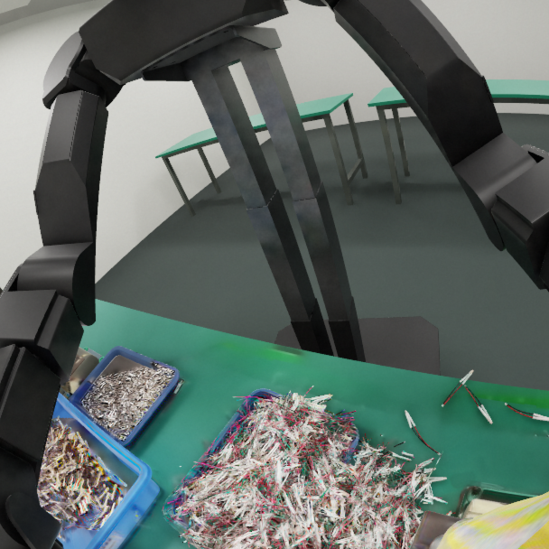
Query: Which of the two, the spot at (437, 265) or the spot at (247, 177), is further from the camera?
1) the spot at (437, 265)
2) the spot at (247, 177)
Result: 1)
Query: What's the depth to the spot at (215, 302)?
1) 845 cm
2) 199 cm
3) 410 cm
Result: 2)
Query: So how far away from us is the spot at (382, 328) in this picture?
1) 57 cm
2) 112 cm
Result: 2)
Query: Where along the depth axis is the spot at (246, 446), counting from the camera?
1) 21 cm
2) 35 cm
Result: 2)
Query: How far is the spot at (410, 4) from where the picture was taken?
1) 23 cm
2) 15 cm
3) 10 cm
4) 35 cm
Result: 1)
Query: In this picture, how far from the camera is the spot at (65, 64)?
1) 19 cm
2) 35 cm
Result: 2)
